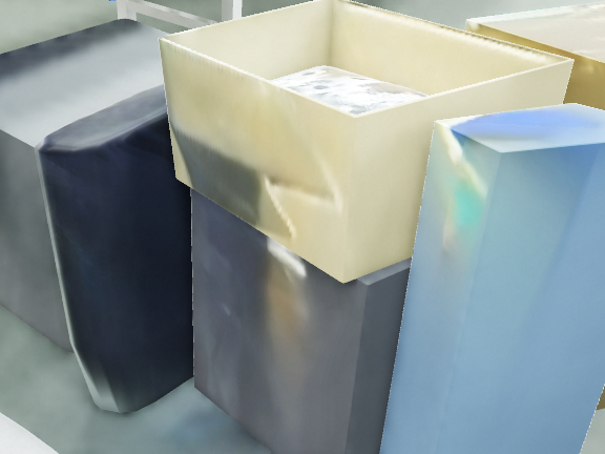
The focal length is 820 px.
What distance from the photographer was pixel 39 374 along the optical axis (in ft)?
4.663

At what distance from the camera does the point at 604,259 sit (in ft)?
3.280

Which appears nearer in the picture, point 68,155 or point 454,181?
point 454,181

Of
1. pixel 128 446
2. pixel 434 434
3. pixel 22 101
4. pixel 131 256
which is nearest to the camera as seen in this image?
pixel 434 434

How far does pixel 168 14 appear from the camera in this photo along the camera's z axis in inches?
94.36

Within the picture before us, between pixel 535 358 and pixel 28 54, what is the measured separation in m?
1.090

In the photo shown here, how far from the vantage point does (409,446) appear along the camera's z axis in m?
1.160

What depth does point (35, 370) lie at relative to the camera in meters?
1.429

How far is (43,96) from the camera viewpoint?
1407 mm

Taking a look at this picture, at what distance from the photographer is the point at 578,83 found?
1172mm

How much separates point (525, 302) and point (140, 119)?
56.1cm

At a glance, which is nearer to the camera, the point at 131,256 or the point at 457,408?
the point at 457,408

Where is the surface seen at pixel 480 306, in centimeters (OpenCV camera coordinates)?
(21.2, 9.5, 98.3)

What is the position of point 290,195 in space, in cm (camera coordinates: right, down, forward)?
(-1.5, -3.8, 101.2)

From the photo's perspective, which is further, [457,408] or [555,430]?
[555,430]

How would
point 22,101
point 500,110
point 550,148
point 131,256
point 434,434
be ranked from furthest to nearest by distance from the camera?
point 22,101 → point 131,256 → point 434,434 → point 500,110 → point 550,148

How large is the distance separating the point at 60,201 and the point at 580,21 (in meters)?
0.840

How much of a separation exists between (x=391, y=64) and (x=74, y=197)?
507 mm

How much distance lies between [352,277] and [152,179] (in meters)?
0.345

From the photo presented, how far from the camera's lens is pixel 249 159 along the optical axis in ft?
3.413

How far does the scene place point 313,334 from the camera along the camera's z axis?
44.01 inches

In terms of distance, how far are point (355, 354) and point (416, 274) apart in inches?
5.28

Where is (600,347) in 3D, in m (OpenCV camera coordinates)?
(0.391, 0.158, 1.091)
